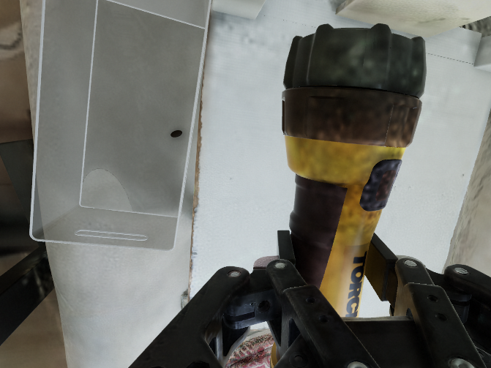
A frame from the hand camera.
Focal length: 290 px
Query: Tell me the horizontal and vertical moves to align the end effector with the clear plastic container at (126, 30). Measure in centimetres. Number only. Use signs: + is right and up.
Result: -22.2, +18.4
Query: In the direction the gripper is pointing, how far off is the clear plastic container in centimetres? Number only.
Result: 30.0
